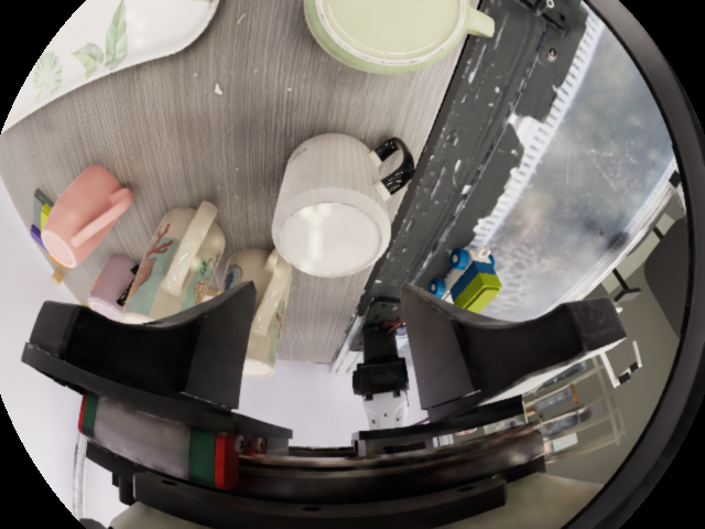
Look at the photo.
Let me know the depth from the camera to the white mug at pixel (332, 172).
~16.1 cm
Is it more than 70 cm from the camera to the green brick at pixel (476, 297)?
no
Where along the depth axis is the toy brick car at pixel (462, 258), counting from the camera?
~30.3 cm
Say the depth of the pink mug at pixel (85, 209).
~16.1 cm
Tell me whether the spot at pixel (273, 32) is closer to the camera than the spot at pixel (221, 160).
yes
